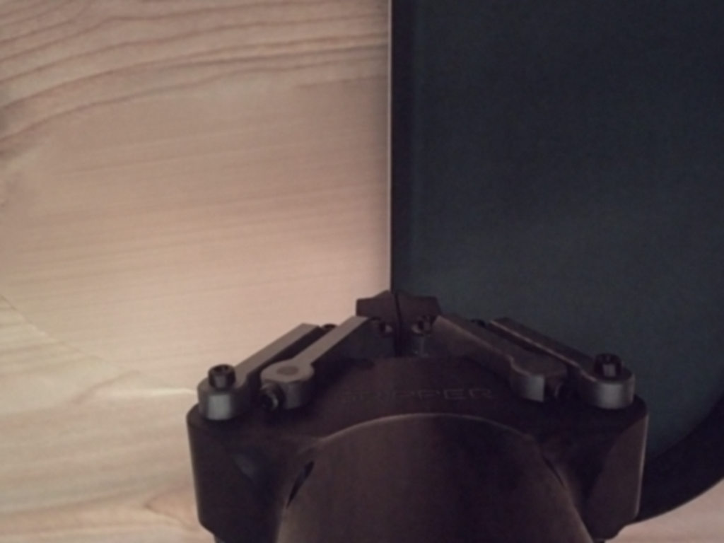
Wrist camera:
what depth is the surface at column 458, row 290 at
[centimeters] Leave out the unit.
24.4
Which of the surface at column 535, row 466 and the surface at column 484, row 141 is at the front, depth-wise?
surface at column 535, row 466
Identify the one closer to the camera: the surface at column 522, row 91 or the surface at column 312, row 426.
surface at column 312, row 426
The surface at column 551, row 179 — depth, in centimeters? Leave out the unit.
23.1
What's the z-distance of the surface at column 435, row 394 from the camera, in centimeters? Leave out the unit.
12.6
I need the actual distance from the surface at column 312, row 426 to the surface at column 484, row 141, not the on-screen one. [centimeters] Leave out the unit.
14.8
